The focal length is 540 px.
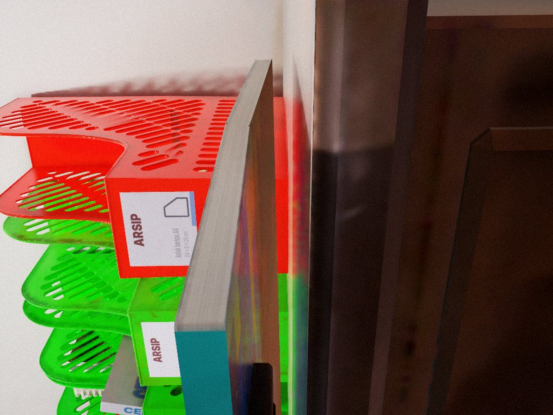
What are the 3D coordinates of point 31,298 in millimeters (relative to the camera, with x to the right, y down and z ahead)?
(-261, 97, 573)

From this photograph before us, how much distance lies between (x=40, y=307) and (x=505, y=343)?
19.53 inches

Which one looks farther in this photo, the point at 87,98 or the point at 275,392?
the point at 87,98

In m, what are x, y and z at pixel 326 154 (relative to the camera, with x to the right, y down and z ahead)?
(0.013, -0.013, 0.136)

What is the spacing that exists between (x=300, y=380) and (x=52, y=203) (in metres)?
0.520

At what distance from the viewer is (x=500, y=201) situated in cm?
16.8

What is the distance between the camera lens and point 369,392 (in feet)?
0.558

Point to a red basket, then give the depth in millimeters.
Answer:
(141,209), 382 millimeters

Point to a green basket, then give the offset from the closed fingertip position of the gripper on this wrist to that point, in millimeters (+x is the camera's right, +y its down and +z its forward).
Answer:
(37, 315), offset (-246, 59, 418)

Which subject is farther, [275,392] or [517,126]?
[275,392]

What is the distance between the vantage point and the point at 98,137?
17.94 inches

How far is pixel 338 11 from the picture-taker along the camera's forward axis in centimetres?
11.8

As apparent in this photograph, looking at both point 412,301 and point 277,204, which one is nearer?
point 412,301

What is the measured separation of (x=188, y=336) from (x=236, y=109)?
115 mm

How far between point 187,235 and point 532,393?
251mm

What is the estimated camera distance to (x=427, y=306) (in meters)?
0.195

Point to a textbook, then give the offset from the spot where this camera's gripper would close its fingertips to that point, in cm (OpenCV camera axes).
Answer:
[209,315], offset (-0.1, -3.9, -7.4)

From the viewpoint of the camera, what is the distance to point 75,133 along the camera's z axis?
0.466 metres

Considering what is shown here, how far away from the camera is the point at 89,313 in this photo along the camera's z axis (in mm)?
579

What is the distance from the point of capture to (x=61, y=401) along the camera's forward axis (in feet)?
2.270
